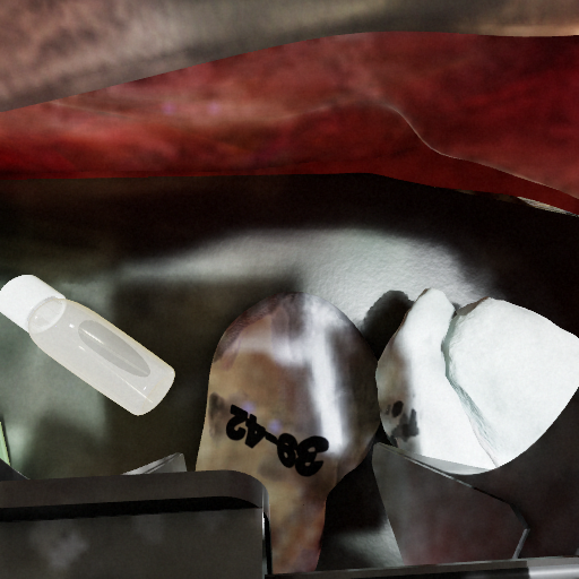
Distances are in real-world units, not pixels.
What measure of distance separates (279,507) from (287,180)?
0.164 metres

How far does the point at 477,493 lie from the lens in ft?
0.262

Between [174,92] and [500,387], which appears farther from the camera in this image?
[500,387]

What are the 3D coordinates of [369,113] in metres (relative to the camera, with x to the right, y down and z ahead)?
(0.038, -0.084, 0.189)

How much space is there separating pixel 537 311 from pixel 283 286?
0.128m

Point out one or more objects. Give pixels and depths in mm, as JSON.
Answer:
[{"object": "small clear bottle", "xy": [102, 362], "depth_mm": 183}]

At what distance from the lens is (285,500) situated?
16.4 centimetres

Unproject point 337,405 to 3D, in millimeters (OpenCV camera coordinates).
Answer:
(22, 52, 177)

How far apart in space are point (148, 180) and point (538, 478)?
9.08 inches

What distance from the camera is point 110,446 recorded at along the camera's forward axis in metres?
0.210

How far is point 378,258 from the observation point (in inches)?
8.20

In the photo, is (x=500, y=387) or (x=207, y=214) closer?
(x=500, y=387)

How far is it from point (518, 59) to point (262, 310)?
0.463 feet

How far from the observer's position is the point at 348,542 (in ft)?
0.622

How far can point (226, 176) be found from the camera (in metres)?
0.228

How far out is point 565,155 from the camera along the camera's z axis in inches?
5.42

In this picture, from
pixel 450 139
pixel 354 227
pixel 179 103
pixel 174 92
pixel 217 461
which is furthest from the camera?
pixel 354 227

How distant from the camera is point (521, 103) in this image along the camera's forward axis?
0.417ft
